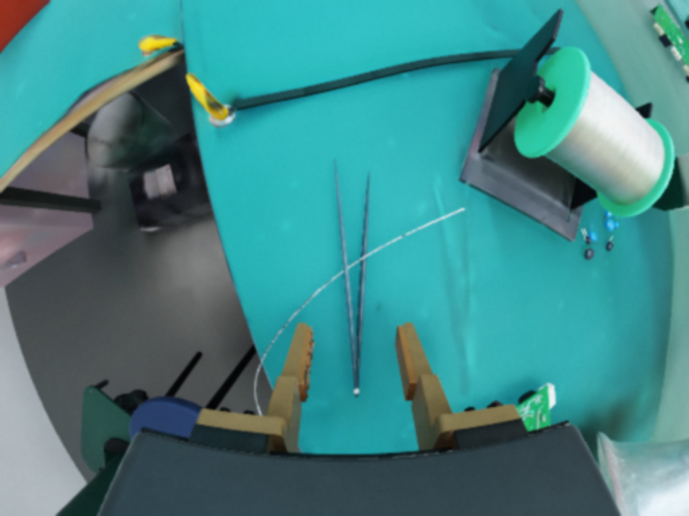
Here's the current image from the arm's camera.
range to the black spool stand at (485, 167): 0.161 metres
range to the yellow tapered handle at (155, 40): 0.158 metres
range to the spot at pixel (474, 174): 0.158 metres
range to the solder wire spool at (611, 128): 0.081 metres
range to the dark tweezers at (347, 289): 0.160 metres
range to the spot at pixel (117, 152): 0.646 metres
